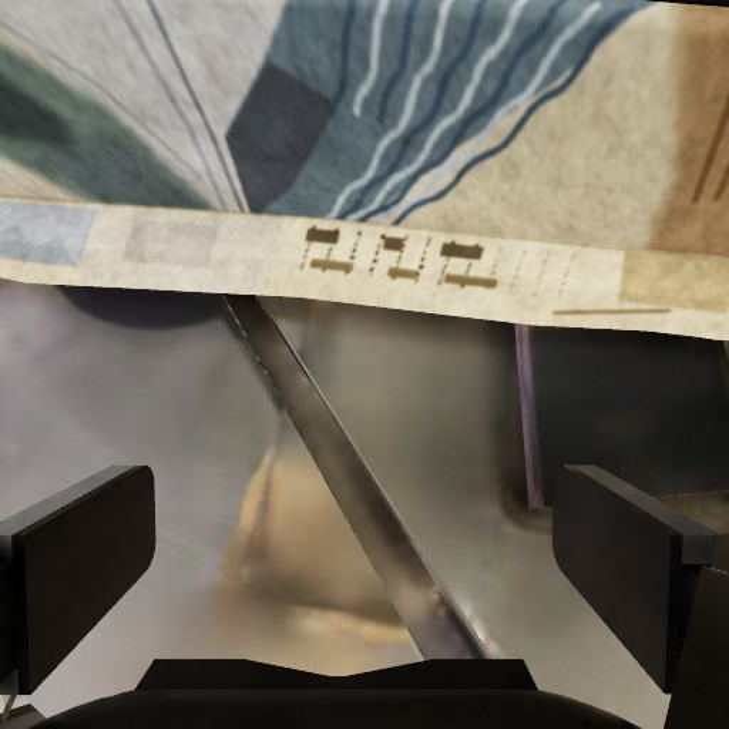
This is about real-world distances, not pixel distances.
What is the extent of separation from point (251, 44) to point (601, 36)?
78 mm

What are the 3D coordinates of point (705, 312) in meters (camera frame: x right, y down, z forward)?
(0.113, -0.017, 0.152)

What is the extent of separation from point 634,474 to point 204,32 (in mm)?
179

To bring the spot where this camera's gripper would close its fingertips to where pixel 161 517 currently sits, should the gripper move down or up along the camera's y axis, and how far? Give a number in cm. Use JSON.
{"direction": "down", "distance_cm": 2.5}

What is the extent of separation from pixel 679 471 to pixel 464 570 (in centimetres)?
8.0

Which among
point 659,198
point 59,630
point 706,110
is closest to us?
point 59,630

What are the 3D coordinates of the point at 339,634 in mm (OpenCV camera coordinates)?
(-8, 91, 155)

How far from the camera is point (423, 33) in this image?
0.102m

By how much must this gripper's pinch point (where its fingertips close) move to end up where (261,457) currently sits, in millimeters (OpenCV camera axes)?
(-37, 5, 72)

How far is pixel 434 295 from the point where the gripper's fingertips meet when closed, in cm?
8.0

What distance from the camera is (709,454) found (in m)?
0.157

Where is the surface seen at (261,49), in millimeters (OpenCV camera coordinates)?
(-25, -75, 109)

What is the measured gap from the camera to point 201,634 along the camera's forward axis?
156 mm

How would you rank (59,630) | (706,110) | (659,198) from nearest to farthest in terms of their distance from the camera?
1. (59,630)
2. (706,110)
3. (659,198)

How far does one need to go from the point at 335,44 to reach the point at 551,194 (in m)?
0.074

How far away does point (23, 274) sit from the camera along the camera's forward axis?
16.5 centimetres

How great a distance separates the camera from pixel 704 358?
0.169m

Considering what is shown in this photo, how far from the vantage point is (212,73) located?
11.6 centimetres

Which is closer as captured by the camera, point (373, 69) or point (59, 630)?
point (59, 630)

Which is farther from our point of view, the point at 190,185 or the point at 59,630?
the point at 190,185

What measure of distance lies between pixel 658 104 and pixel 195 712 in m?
0.141

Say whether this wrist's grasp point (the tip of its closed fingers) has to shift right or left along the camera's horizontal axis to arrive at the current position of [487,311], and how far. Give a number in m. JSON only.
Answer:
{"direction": "right", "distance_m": 0.044}

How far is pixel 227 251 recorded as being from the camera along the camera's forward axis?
0.162 m

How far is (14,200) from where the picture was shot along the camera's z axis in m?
0.171

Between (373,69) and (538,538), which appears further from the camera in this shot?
(538,538)

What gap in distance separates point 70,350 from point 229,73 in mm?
136

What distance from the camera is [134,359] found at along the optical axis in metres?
0.191
